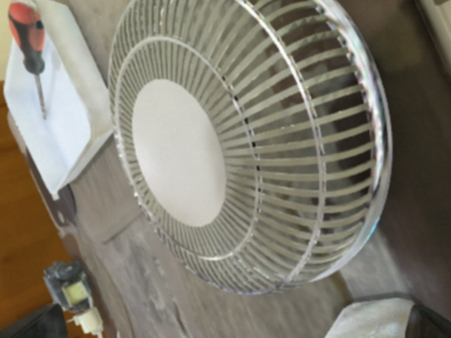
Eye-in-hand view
### For alignment with the spot at pixel (102,84), is a left correction of the hand required? Answer yes or no.
yes

### For alignment with the spot at pixel (145,125), is a left correction of the hand required? Answer yes or no.
yes

### From the fingertips, how far forward (along the gripper axis) is the spot at pixel (251,172)? (in m) Tell me briefly.
Estimated 0.083 metres.

### Move the end effector until it points at the spot at pixel (251,172) — how far in each direction, sideways and vertical? (in m) Tell me briefly.
Just 0.006 metres to the right and 0.010 metres up.

### After going 0.3 metres forward, am I still short of the spot at pixel (145,125)? Answer yes or no.
no

### Tell me the distance from the camera to the spot at pixel (102,84). (in m) Answer in a sentence.
The depth is 0.346 metres.

